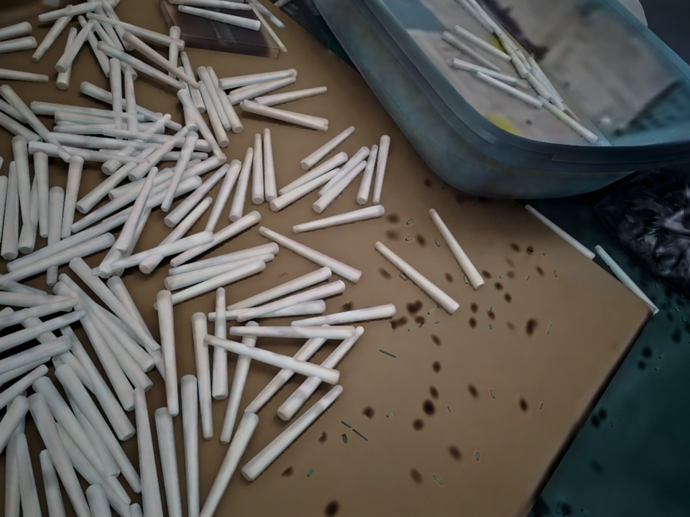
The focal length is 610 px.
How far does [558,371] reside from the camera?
0.29 m

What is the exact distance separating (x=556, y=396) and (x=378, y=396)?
87 mm

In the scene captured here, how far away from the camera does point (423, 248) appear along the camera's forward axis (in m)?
0.32

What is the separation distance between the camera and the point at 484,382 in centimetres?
27.2

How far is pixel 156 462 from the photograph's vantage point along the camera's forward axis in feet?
0.69

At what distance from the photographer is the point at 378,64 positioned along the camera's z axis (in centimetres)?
36.7

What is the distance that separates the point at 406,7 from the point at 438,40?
0.04 meters

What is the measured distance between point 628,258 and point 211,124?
0.26m

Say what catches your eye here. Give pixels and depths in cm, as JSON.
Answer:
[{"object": "white tapered stick", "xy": [292, 245], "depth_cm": 28.5}]

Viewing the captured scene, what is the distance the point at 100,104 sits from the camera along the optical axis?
0.31 metres

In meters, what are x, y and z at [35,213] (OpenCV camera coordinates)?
(-0.128, -0.019, 0.252)

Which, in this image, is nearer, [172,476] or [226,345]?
[172,476]

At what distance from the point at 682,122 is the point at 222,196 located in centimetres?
30.2

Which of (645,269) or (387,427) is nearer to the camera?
(387,427)

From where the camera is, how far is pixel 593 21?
1.459ft

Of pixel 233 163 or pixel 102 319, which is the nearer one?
pixel 102 319

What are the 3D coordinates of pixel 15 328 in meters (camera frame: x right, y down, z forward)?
(-0.121, 0.026, 0.224)

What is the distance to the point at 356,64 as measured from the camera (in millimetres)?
397
